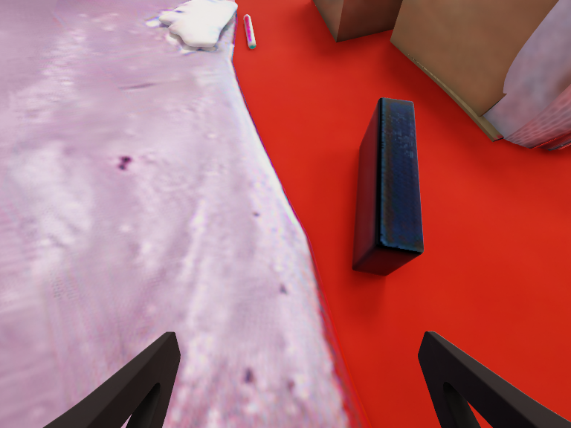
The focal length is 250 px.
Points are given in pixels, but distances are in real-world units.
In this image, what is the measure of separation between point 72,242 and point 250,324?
18.8 centimetres

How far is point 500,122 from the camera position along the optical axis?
30.8cm

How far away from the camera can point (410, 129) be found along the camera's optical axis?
22.3 centimetres

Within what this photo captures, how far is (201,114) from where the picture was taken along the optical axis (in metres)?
0.321

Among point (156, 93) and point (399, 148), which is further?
point (156, 93)

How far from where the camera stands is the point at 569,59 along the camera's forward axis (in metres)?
0.226

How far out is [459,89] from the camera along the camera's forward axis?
1.117 ft

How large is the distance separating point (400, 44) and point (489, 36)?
0.133 m

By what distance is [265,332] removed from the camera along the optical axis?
209 millimetres

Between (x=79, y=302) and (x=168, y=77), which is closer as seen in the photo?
(x=79, y=302)

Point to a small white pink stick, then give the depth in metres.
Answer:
(249,36), 0.388 metres

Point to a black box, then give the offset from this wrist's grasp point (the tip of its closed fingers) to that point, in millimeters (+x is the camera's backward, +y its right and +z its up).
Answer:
(386,130), offset (-129, 84, 121)

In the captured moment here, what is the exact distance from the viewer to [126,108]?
32.4 cm

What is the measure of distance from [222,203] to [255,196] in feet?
0.113

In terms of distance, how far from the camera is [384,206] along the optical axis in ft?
0.614

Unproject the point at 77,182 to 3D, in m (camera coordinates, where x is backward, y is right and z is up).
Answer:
(-0.272, -0.223, 0.034)

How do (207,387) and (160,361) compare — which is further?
(207,387)

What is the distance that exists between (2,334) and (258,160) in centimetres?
26.8

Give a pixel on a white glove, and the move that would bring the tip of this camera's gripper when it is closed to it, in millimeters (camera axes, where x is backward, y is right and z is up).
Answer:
(208, 23), offset (-296, -124, 341)

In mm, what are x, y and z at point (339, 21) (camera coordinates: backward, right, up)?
(-379, 81, 289)
